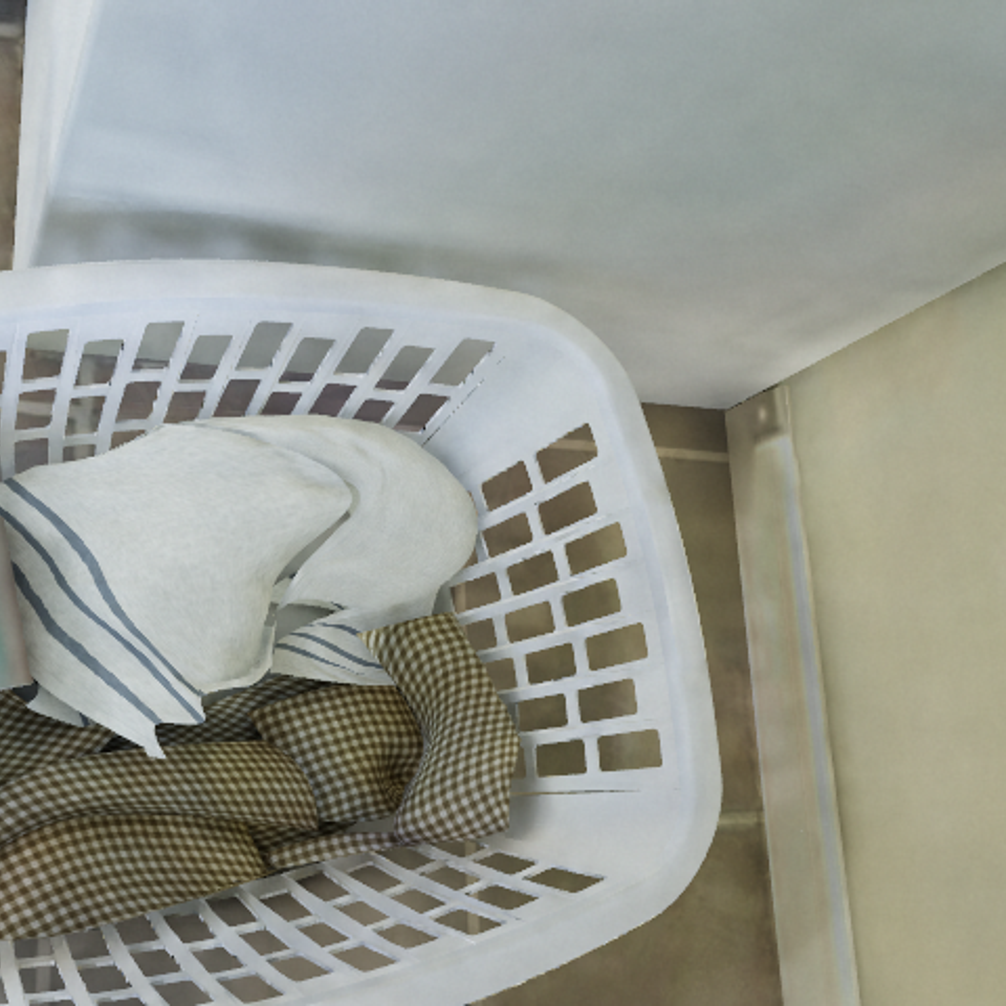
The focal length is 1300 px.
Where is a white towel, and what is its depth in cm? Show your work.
Pixel: (179, 516)
Edges: (23, 635), (467, 493)
Span in the image = √((467 - 23)² + (635 - 493)²) = 466 px
Real span ≈ 31.8 cm
Distance = focal length · real span / span in the image = 1300 · 31.8 / 466 = 88.7 cm
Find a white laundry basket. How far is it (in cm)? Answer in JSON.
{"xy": [654, 835], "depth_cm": 78.3}
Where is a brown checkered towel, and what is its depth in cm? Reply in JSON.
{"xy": [24, 826], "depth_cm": 79.3}
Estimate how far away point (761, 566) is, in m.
1.097
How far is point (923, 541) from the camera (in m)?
0.939
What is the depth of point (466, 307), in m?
0.802
